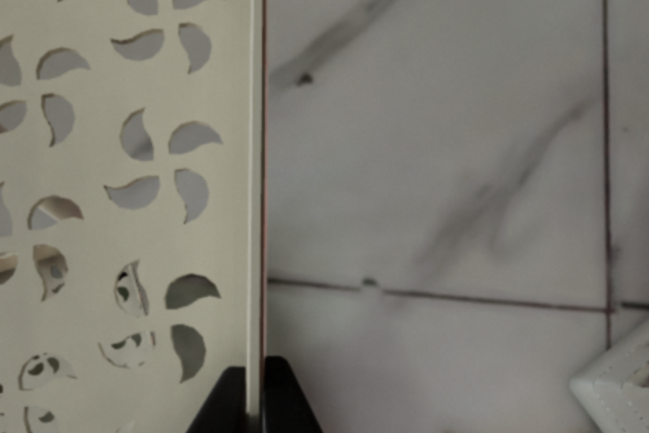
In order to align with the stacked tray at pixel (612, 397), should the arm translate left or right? right
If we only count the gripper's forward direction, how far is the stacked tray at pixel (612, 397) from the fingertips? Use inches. 8.8 inches
